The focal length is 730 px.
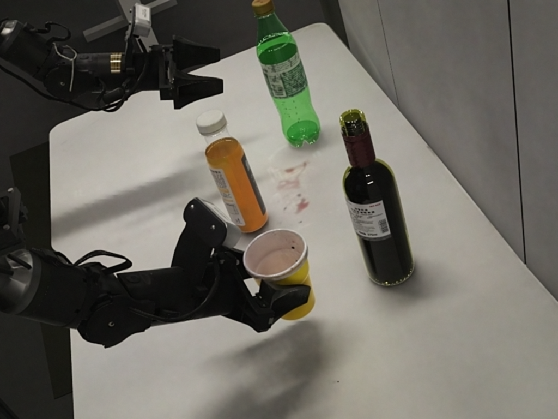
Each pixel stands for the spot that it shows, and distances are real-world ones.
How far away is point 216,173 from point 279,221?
0.129m

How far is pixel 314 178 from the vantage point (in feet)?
3.607

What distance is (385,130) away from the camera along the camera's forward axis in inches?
44.94

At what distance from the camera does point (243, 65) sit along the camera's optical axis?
143.5 centimetres

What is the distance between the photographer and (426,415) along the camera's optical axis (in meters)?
0.750

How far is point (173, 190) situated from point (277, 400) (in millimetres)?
470

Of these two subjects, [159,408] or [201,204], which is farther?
[159,408]

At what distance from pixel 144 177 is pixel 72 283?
60.1cm

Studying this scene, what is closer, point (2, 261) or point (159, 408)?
point (2, 261)

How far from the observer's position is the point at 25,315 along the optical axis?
627 millimetres

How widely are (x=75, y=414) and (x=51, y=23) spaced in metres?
0.537

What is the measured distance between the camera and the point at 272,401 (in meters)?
0.817

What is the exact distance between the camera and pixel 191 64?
1.136 m

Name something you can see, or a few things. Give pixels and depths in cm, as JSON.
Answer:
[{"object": "dark wine bottle", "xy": [371, 175], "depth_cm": 79.7}, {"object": "orange juice bottle", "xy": [248, 201], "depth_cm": 100.8}, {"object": "green soda bottle", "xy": [297, 111], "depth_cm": 111.8}, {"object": "cup", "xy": [267, 252], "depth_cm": 83.7}]

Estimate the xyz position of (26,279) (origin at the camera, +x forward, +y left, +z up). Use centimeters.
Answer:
(61.1, 21.2, -5.9)

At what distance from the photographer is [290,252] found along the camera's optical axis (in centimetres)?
83.6

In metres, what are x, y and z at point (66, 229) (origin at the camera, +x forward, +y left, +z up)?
(1.180, 0.345, -0.033)

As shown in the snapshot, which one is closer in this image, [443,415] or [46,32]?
[443,415]
